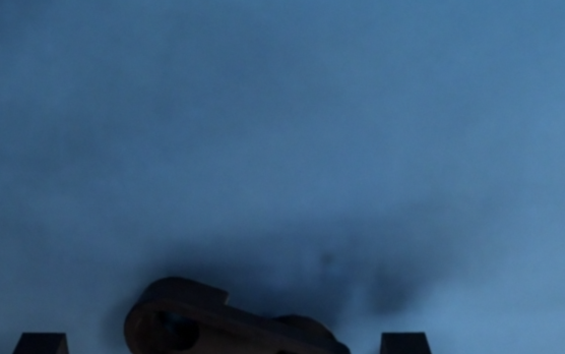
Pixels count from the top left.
From where the picture was taken, pixel x=196, y=313 is about one hundred thirty-five millimetres away.
Pixel x=176, y=344 lies at roughly one hundred forty-seven millimetres from the camera.
In camera coordinates, pixel x=159, y=350 has a depth of one hundred forty-six millimetres.
The z-distance from the camera to pixel x=212, y=301 is one hundred thirty-eight millimetres.
Pixel x=268, y=343 appears at a camera distance of one hundred thirty-four millimetres.
Straight-line distance, pixel x=294, y=325 to pixel x=212, y=301: eighteen millimetres.
The straight-line distance between pixel x=159, y=350 and pixel x=268, y=343 is twenty-seven millimetres.
